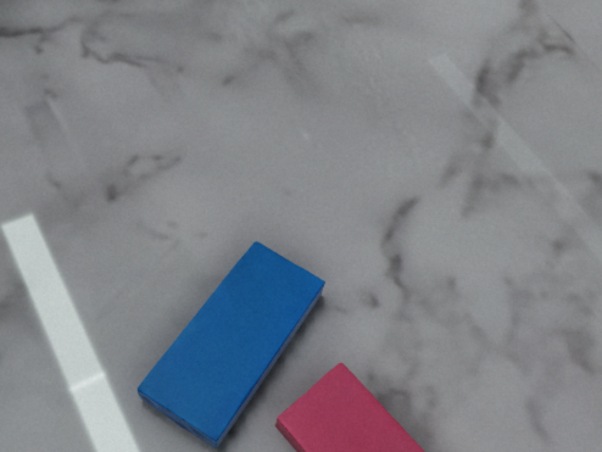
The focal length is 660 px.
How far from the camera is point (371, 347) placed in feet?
0.507

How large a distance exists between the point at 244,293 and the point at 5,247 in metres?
0.057

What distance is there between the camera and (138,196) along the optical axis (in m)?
0.169

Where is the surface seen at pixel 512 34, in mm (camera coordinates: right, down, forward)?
(72, -65, 220)

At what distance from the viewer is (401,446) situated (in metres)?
0.137

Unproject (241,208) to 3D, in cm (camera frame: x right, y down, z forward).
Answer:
(-1.5, -0.4, 17.1)

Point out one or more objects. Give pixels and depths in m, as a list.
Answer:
- blue block (243, 339): 0.145 m

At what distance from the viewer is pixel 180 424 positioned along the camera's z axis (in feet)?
0.458

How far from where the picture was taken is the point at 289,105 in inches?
7.53

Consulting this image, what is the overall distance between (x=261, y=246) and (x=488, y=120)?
86 millimetres

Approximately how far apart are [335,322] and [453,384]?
0.031 m

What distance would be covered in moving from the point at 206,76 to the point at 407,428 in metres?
0.113

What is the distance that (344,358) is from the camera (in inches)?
6.00

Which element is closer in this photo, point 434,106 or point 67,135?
point 67,135

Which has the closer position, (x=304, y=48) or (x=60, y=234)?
(x=60, y=234)

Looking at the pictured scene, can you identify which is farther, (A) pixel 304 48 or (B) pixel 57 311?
(A) pixel 304 48

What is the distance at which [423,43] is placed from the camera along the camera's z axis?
0.212m

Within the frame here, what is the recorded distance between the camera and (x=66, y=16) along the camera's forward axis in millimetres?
200
